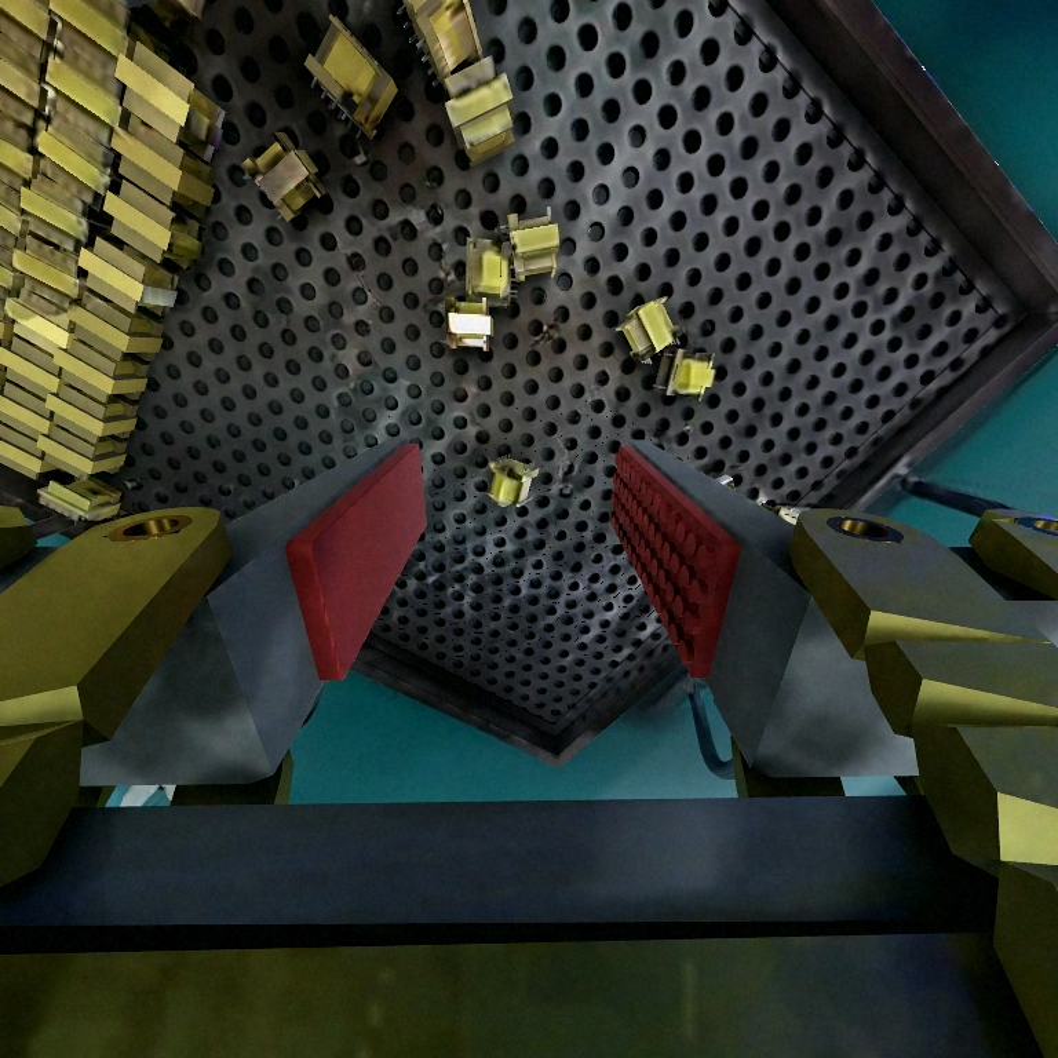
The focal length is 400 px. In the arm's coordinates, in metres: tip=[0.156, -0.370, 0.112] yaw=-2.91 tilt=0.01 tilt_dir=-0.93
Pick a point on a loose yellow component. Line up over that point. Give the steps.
Loose yellow component: at (515, 474)
Spot straight below the gripper: (519, 439)
Gap right in the image ≈ -0.001 m
Gap up in the image ≈ -0.010 m
Image right, in the arm's axes = (cos(yaw), sin(yaw)) = (cos(-2.91), sin(-2.91)) = (-0.973, -0.230)
Image up, in the arm's axes = (-sin(yaw), cos(yaw)) = (0.230, -0.973)
Move = gap right × image right + gap up × image up = -0.001 × (-0.973, -0.230) + (-0.010) × (0.230, -0.973) = (-0.001, 0.010) m
Target = tip + move = (0.156, -0.370) + (-0.001, 0.010) = (0.155, -0.360) m
Distance to move = √((-0.001)² + 0.010²) = 0.010 m
Already lined up (within 0.02 m)? 0.010 < 0.02, so yes
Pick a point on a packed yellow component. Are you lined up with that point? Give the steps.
Packed yellow component: at (119, 409)
Spot straight below the gripper: (519, 439)
Gap right in the image ≈ -0.146 m
Gap up in the image ≈ 0.011 m
Image right, in the arm's axes = (cos(yaw), sin(yaw)) = (cos(-2.91), sin(-2.91)) = (-0.973, -0.230)
Image up, in the arm's axes = (-sin(yaw), cos(yaw)) = (0.230, -0.973)
Move = gap right × image right + gap up × image up = -0.146 × (-0.973, -0.230) + 0.011 × (0.230, -0.973) = (0.145, 0.023) m
Target = tip + move = (0.156, -0.370) + (0.145, 0.023) = (0.301, -0.347) m
Distance to move = √(0.145² + 0.023²) = 0.147 m
Lined up (within 0.02 m)? 0.147 ≥ 0.02, so no
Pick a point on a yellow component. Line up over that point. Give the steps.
Yellow component: at (149, 278)
Spot straight below the gripper: (519, 439)
Gap right in the image ≈ -0.117 m
Gap up in the image ≈ 0.051 m
Image right, in the arm's axes = (cos(yaw), sin(yaw)) = (cos(-2.91), sin(-2.91)) = (-0.973, -0.230)
Image up, in the arm's axes = (-sin(yaw), cos(yaw)) = (0.230, -0.973)
Move = gap right × image right + gap up × image up = -0.117 × (-0.973, -0.230) + 0.051 × (0.230, -0.973) = (0.126, -0.023) m
Target = tip + move = (0.156, -0.370) + (0.126, -0.023) = (0.282, -0.393) m
Distance to move = √(0.126² + (-0.023)²) = 0.128 m
Already lined up (within 0.02 m)? 0.128 ≥ 0.02, so no
